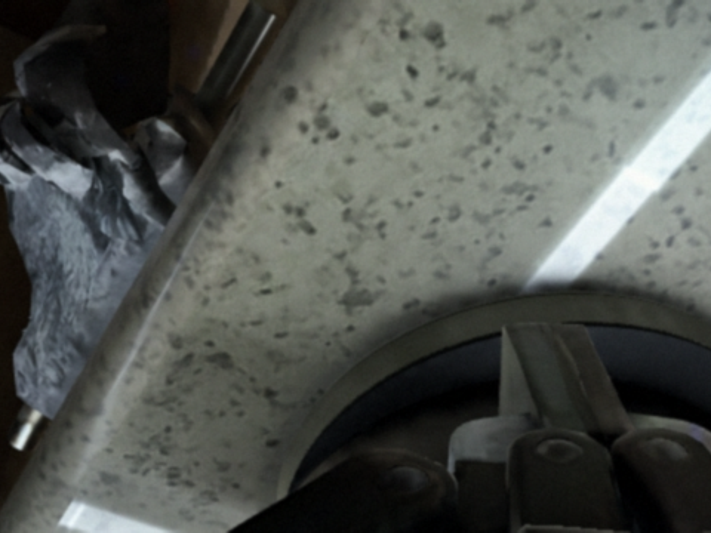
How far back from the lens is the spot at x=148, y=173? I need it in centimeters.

It's roughly 32.8 centimetres from the lens.

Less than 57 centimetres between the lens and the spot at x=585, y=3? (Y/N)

Y.

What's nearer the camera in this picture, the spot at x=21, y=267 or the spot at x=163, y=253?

The spot at x=163, y=253, I think.

